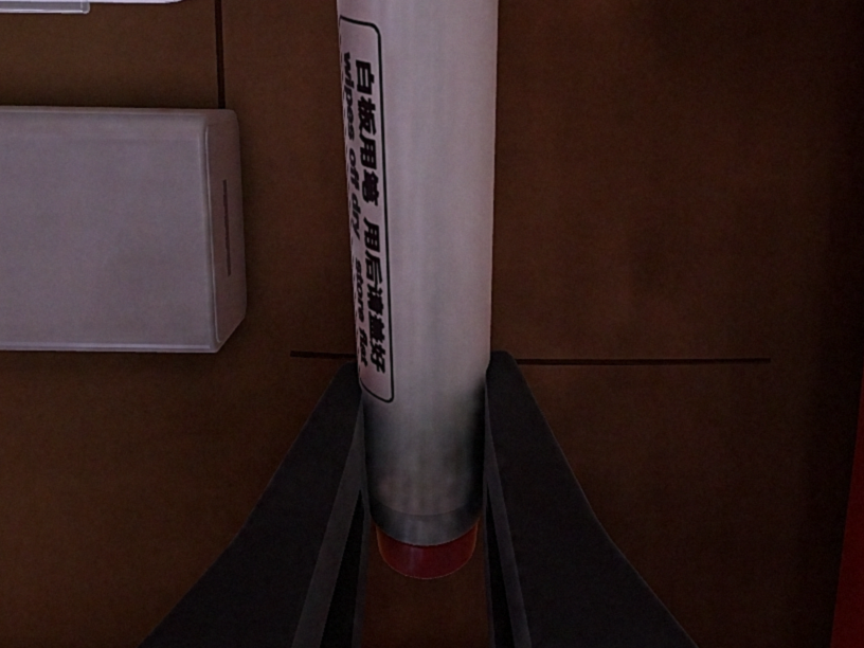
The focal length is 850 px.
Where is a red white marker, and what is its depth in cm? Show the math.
Position in the image: (425, 159)
Edges: (346, 154), (494, 154)
Size in the image = 494 - 346 = 148 px
True size ≈ 1.5 cm
Depth = focal length * true size / size in the image = 850 * 1.5 / 148 = 8.6 cm
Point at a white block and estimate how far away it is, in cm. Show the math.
Position in the image: (2, 245)
Edges: (53, 350), (57, 107)
Size in the image = sqrt((57 - 53)^2 + (350 - 107)^2) = 243 px
True size ≈ 3.3 cm
Depth = focal length * true size / size in the image = 850 * 3.3 / 243 = 11.5 cm
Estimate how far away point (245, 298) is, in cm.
13.5
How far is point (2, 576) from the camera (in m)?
0.146
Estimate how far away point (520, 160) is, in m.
0.134
